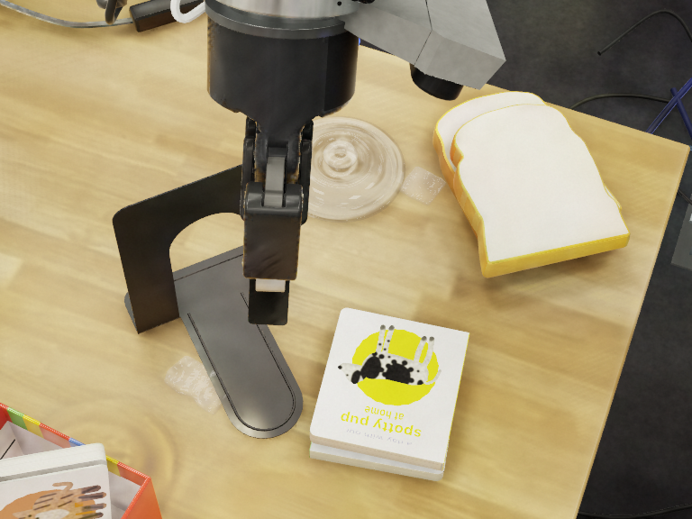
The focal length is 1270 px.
How far is the lamp cable seen at <138, 15> from me, looking through this camera? Answer: approx. 40.5 inches
Give me the range from the camera to the book seen at <390, 396>. Answer: approx. 33.0 inches
If I'm looking through this camera, how far away is the black bookend seen at <223, 295>? Answer: approx. 35.6 inches
From this vantage point, how far off is the surface at <182, 326>? Answer: approx. 35.1 inches
What is the depth value of the surface at <505, 205>? Answer: approx. 35.8 inches
The surface at <40, 173> is how far from the camera? Answer: approx. 37.9 inches
the depth at the surface at <559, 447>? Answer: approx. 33.4 inches
Depth reading at the surface at <89, 368>? Answer: approx. 34.4 inches
